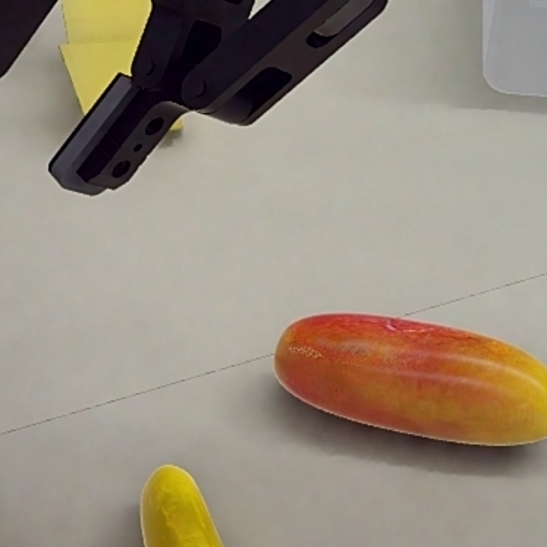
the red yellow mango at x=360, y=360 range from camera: 66.7 centimetres.
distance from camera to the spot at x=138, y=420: 70.0 centimetres.
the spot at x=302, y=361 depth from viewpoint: 67.6 centimetres.
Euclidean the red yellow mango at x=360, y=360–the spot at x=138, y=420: 9.9 centimetres.
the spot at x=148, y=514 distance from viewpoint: 62.2 centimetres.
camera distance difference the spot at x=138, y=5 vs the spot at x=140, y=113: 43.7 centimetres.
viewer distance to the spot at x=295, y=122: 88.3 centimetres.
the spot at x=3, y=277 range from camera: 78.0 centimetres.
